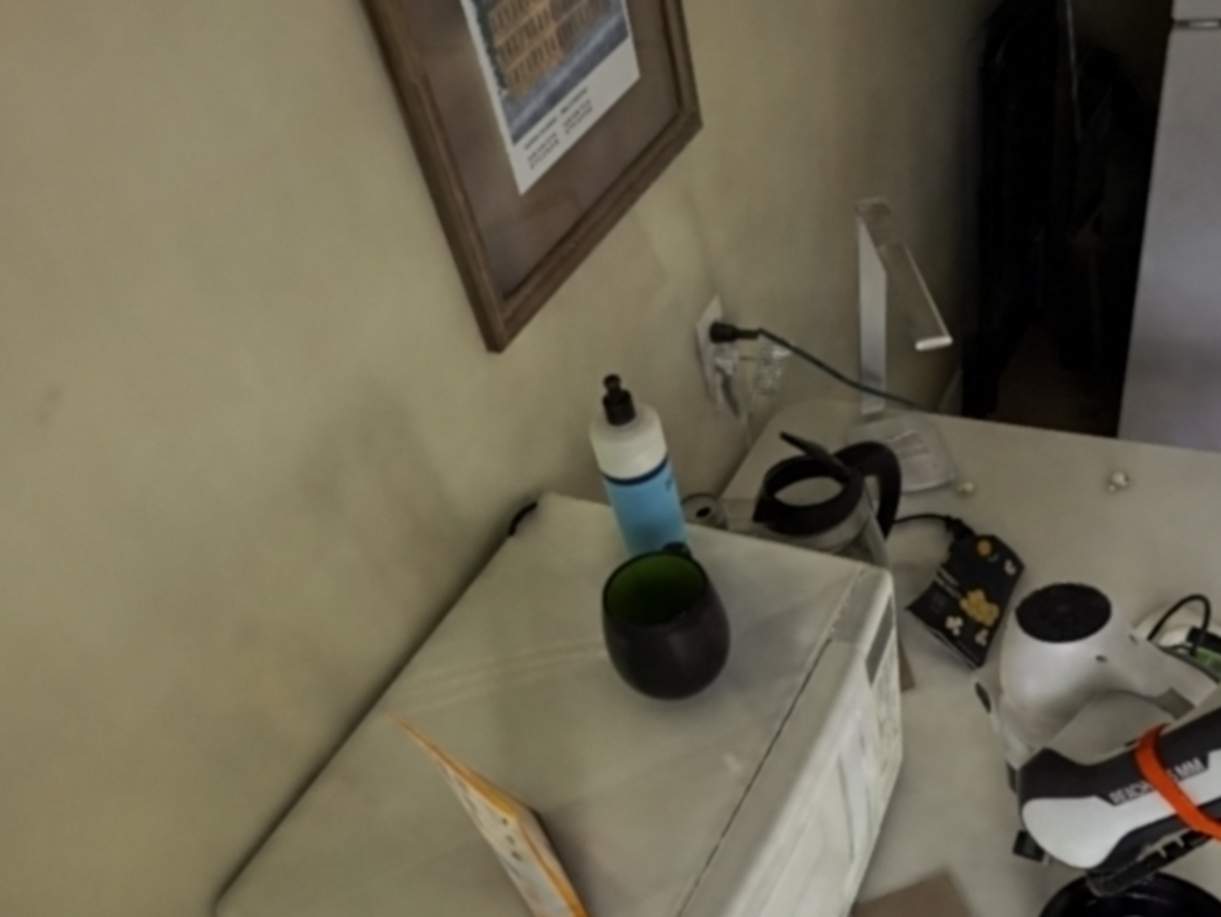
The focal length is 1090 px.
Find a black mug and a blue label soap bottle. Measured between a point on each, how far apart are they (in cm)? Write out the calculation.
Black mug: at (652, 614), depth ≈ 96.4 cm
Blue label soap bottle: at (654, 497), depth ≈ 96.0 cm
Offset in the image plane ≈ 10.3 cm
Depth offset = 96.4 - 96.0 = 0.4 cm
Total distance = sqrt(offset in the image plane^2 + depth offset^2) = sqrt(10.3^2 + 0.4^2) = 10.3 cm
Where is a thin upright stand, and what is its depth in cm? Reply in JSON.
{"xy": [882, 257], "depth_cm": 117.8}
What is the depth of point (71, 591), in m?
0.731
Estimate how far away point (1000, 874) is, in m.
1.090
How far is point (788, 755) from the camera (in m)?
0.871
